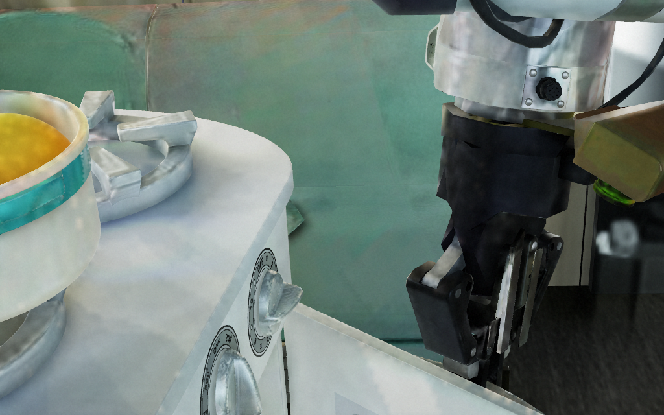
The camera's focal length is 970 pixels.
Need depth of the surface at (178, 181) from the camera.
It's roughly 54.4 cm from the lens.
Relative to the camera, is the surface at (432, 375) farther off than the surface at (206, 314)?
yes
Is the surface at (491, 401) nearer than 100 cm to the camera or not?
yes
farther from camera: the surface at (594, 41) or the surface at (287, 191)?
The surface at (287, 191) is the farther one.
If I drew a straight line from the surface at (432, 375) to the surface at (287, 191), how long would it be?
Somewhere around 13.0 cm.
